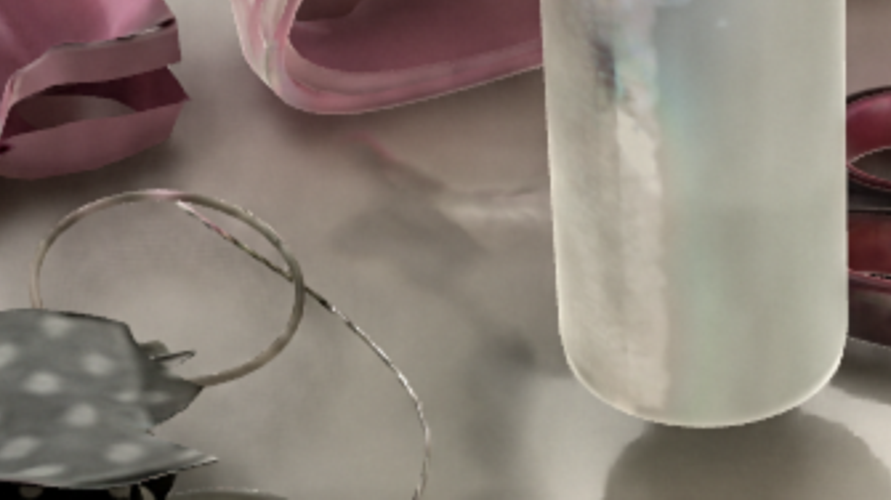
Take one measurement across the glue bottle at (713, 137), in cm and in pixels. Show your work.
True size ≈ 3.7 cm
Edge pixels: (548, 147), (845, 130)
Size in pixels = √((845 − 548)² + (147 − 130)²) = 297 px
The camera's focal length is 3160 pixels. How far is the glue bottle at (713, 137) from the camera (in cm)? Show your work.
Depth = focal length × true size ÷ size in pixels = 3160 × 3.7 ÷ 297 = 39.4 cm
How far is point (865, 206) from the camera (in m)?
0.447
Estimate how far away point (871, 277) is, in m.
0.429
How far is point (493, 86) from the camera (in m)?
0.502
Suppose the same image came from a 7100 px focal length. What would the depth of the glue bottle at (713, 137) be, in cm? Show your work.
Depth = focal length × true size ÷ size in pixels = 7100 × 3.7 ÷ 297 = 88.5 cm
